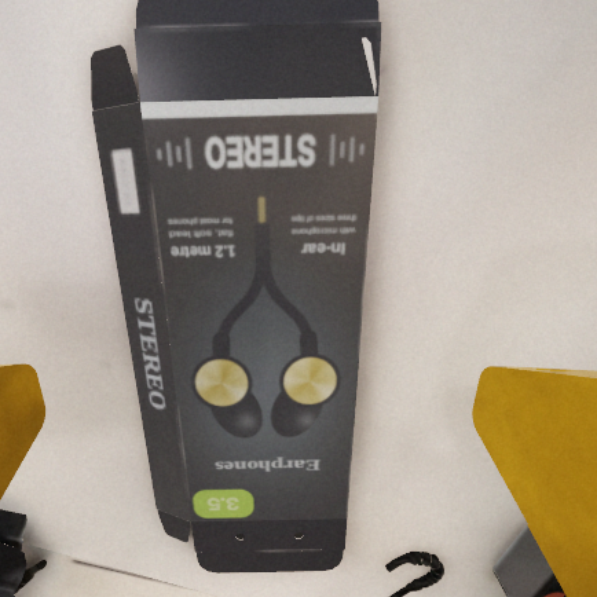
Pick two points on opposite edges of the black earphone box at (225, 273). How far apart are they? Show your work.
True span: about 8.8 cm
Edges: (118, 273), (365, 273)
Span in pixels = 365 - 118 = 247 px
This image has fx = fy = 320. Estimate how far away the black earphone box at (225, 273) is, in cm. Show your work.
Distance = focal length * true span / span in pixels = 320 * 8.8 / 247 = 11.4 cm
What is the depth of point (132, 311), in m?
0.12
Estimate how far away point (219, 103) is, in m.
0.10
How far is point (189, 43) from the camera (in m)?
0.09
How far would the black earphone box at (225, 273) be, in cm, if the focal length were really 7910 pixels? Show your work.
Distance = focal length * true span / span in pixels = 7910 * 8.8 / 247 = 281.8 cm
